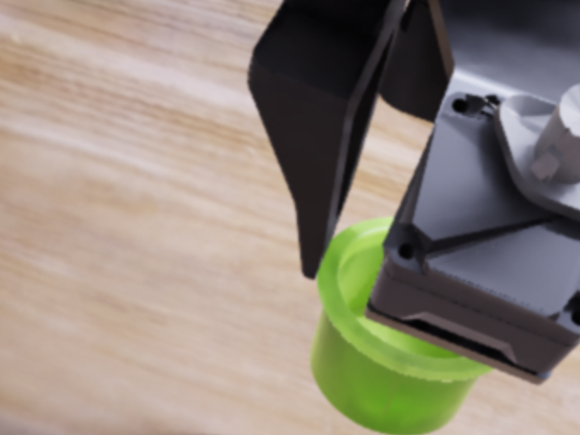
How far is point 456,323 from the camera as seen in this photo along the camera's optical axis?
0.489 ft

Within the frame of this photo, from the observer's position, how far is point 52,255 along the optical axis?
0.381m

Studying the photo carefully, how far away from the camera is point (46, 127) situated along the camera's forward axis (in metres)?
0.424

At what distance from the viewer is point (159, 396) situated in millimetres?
351

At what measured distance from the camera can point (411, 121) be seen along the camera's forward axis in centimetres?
47.7

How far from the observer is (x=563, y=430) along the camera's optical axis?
0.379m

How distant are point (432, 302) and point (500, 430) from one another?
0.239 meters

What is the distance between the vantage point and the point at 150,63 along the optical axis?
18.31 inches

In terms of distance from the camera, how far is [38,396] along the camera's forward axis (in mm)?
341

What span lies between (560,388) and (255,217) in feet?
0.381

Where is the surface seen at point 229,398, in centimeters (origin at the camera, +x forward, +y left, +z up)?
(35.7, 1.8, -5.4)

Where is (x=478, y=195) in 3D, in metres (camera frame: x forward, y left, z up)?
(0.142, -0.022, 0.003)

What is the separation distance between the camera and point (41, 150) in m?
0.415

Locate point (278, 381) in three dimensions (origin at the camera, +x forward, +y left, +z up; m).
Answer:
(0.366, 0.004, -0.050)

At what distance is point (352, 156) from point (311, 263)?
27 millimetres
